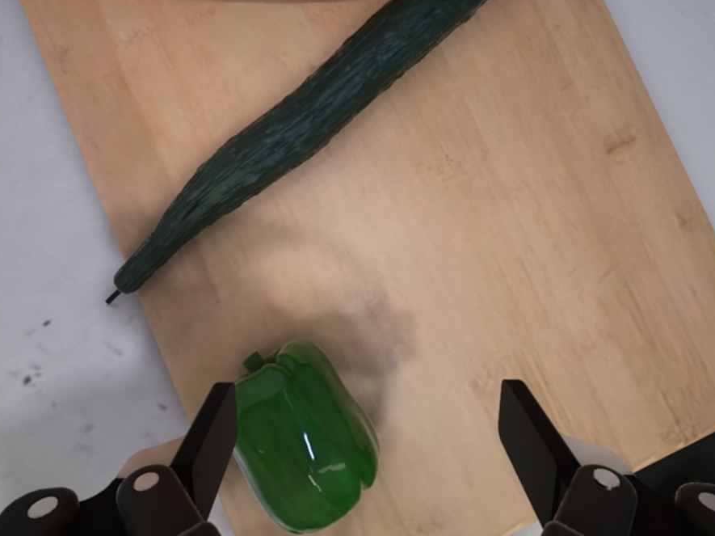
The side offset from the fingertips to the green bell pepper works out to 35 millimetres left.
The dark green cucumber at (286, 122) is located 147 millimetres from the end effector's fingertips.
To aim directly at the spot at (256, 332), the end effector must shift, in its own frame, down.
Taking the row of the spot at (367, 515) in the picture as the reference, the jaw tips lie above it.
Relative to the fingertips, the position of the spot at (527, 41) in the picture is higher.
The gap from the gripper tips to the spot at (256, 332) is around 128 millimetres.
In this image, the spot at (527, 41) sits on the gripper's right.
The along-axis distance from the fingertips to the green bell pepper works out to 36 millimetres.
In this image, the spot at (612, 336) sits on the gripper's right.
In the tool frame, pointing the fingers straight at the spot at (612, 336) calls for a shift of 162 millimetres right and 41 millimetres down.
